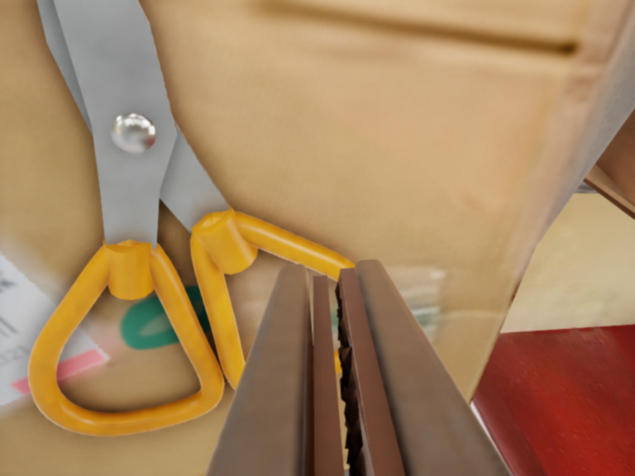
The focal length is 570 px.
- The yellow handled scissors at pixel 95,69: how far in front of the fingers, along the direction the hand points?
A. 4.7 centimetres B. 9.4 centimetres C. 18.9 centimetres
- A
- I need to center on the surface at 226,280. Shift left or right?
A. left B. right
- A
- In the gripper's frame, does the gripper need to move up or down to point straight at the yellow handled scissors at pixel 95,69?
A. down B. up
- B
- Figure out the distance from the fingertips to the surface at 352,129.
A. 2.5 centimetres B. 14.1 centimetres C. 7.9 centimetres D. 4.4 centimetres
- C
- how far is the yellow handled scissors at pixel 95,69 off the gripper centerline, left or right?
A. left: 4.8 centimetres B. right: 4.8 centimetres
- A
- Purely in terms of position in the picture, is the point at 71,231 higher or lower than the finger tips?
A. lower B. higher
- B
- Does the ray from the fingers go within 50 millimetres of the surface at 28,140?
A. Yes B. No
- B
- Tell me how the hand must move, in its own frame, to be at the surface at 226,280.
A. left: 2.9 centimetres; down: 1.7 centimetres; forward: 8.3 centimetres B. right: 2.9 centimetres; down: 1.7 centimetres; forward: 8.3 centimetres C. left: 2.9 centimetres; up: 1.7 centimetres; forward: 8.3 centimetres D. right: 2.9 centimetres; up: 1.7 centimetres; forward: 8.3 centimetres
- A
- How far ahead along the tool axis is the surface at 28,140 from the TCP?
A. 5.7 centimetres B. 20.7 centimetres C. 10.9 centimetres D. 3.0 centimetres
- A
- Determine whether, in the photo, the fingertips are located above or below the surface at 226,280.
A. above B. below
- B
